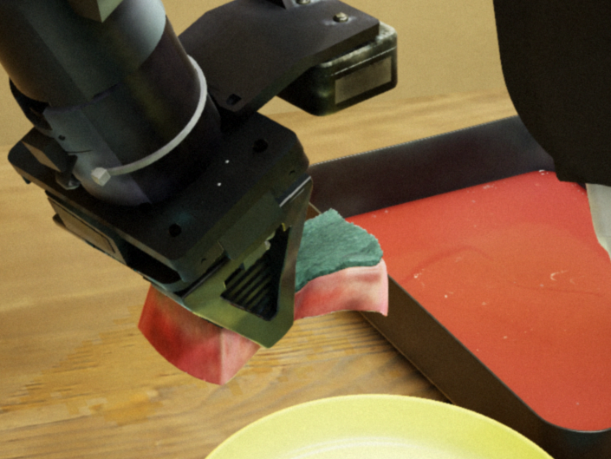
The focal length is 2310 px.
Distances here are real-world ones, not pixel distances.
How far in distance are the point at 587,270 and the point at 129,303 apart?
24.1cm

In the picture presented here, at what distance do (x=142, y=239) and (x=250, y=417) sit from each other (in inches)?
12.69

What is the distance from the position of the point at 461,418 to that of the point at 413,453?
0.027 metres

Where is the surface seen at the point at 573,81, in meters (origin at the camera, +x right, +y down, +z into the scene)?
(0.066, -0.036, 0.566)

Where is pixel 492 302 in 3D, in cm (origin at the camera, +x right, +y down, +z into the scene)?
(9.6, 3.7, 118.4)

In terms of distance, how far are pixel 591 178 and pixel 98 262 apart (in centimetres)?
67.2

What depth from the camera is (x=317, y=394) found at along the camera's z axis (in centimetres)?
112.5

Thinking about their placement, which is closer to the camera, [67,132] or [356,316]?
[67,132]

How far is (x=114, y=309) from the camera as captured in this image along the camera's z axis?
3.879 ft

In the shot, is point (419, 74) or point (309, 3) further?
point (419, 74)

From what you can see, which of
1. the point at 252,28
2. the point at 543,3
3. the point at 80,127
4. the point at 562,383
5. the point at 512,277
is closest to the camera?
the point at 543,3

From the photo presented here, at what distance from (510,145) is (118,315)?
25.4cm

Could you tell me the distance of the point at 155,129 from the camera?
785mm

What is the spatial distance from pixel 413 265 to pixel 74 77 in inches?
18.89

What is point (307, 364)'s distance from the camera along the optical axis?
114.7cm

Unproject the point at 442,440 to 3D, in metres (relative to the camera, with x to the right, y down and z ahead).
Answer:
(0.062, 0.095, 1.044)

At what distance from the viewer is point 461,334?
1.160 metres

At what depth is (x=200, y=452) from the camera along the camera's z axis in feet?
3.546

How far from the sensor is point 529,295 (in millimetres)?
1192

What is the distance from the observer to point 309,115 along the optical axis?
1.371m

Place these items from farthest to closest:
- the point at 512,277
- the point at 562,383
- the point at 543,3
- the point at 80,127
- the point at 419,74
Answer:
the point at 419,74 → the point at 512,277 → the point at 562,383 → the point at 80,127 → the point at 543,3

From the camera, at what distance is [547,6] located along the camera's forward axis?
0.563 m

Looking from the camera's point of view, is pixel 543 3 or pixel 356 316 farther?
pixel 356 316
